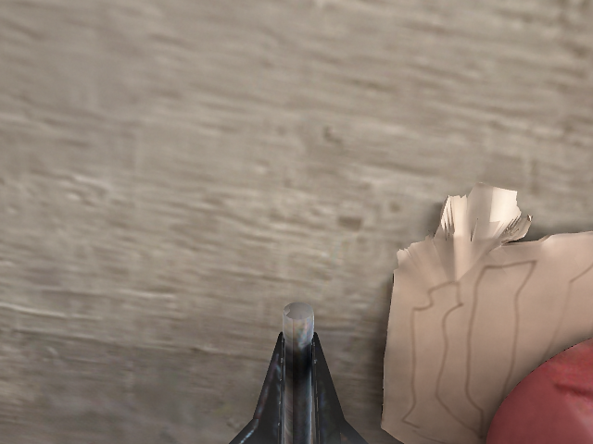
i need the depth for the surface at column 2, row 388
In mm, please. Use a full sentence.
The surface at column 2, row 388 is at a depth of 137 millimeters.
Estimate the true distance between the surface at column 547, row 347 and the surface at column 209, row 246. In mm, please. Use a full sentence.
The vector from the surface at column 547, row 347 to the surface at column 209, row 246 has a length of 120 millimeters.
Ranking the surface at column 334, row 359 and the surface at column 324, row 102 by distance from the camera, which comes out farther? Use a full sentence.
Ranking the surface at column 334, row 359 and the surface at column 324, row 102 by depth, the farther comes out as the surface at column 334, row 359.
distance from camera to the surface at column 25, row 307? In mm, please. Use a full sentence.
Relative to the camera, the surface at column 25, row 307 sits at a depth of 122 millimeters.
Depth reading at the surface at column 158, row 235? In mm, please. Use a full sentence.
Judging by eye, the surface at column 158, row 235 is 112 millimeters from the camera.
